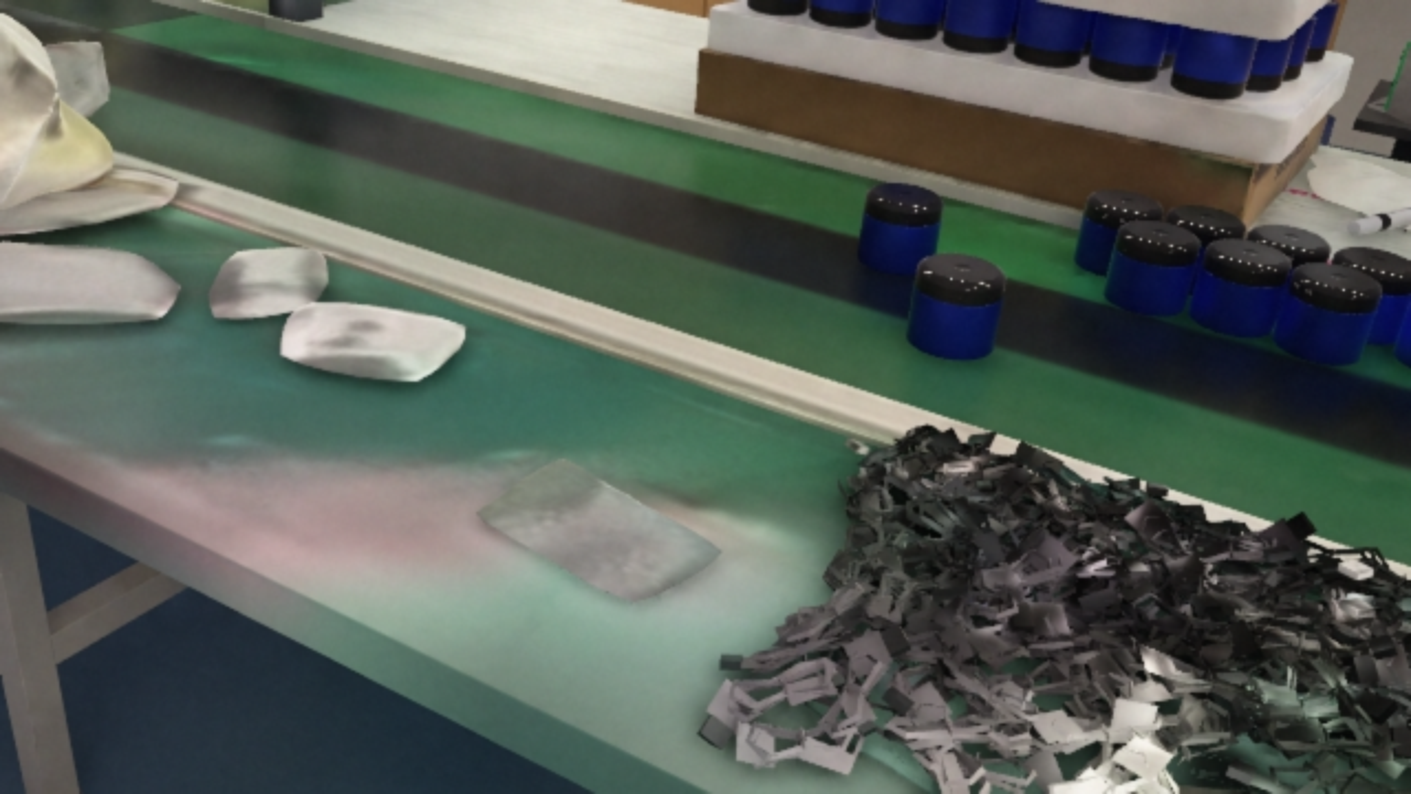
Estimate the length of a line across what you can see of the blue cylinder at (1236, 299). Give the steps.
Real span ~ 7.0 cm
Opposite edges: (1227, 334), (1252, 242)
Span in the image = sqrt((1252 - 1227)**2 + (334 - 242)**2) = 95 px
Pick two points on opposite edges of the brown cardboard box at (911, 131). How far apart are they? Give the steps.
Real span ~ 54.5 cm
Opposite edges: (694, 109), (1298, 172)
Span in the image = sqrt((1298 - 694)**2 + (172 - 109)**2) = 607 px
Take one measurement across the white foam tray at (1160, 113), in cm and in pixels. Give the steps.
Real span ~ 49.1 cm
Opposite edges: (763, 60), (1329, 110)
Span in the image = sqrt((1329 - 763)**2 + (110 - 60)**2) = 568 px
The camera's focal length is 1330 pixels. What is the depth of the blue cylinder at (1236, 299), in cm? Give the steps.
Distance = focal length * real span / span in the image = 1330 * 7.0 / 95 = 98.0 cm
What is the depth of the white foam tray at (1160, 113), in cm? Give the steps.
Distance = focal length * real span / span in the image = 1330 * 49.1 / 568 = 115.0 cm
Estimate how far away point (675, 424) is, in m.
0.754
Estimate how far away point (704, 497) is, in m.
0.687
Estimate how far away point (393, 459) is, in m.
0.696
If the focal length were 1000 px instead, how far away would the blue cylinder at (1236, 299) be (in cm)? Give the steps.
Distance = focal length * real span / span in the image = 1000 * 7.0 / 95 = 73.7 cm
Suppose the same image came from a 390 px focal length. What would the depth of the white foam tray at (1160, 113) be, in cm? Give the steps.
Distance = focal length * real span / span in the image = 390 * 49.1 / 568 = 33.7 cm
